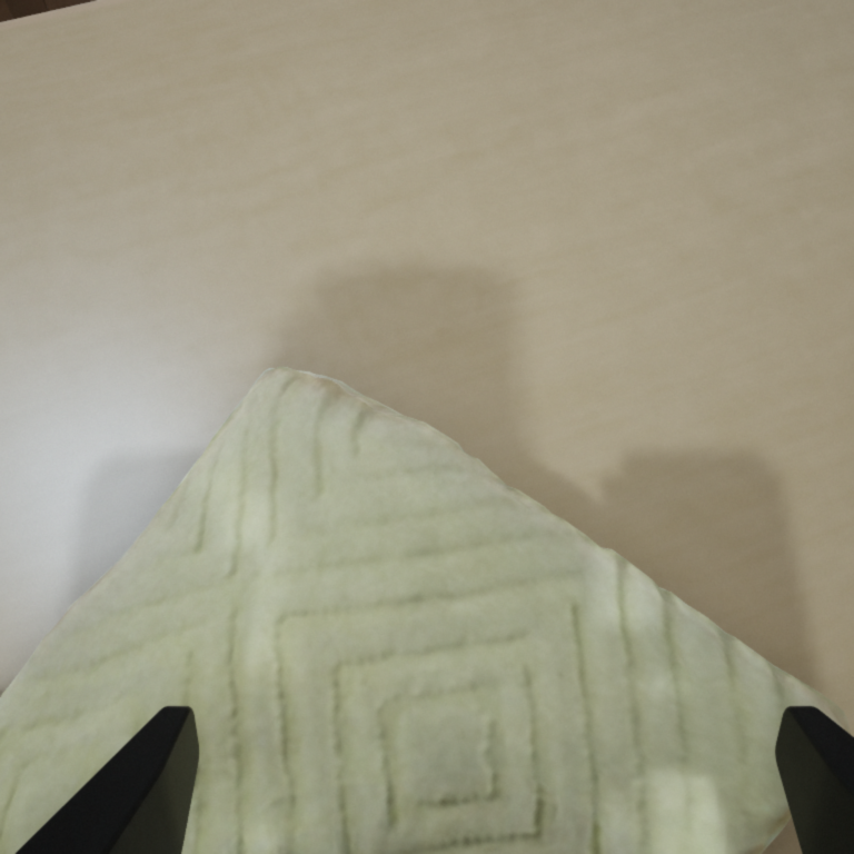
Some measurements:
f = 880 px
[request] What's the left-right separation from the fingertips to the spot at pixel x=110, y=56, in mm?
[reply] left by 131 mm
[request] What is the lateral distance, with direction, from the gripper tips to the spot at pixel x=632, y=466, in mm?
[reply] right by 53 mm
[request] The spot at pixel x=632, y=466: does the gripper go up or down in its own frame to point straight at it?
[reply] down
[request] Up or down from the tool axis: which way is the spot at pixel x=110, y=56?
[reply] up
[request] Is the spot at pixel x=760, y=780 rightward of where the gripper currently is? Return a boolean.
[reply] true
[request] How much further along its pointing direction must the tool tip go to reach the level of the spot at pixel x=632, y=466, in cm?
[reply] 13.4 cm
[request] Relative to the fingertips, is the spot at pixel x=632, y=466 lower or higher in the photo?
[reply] higher
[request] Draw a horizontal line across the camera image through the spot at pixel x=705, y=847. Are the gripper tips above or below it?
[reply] above
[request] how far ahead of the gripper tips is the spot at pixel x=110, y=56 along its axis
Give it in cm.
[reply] 26.9 cm
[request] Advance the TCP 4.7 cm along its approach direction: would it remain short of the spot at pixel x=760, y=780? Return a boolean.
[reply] false
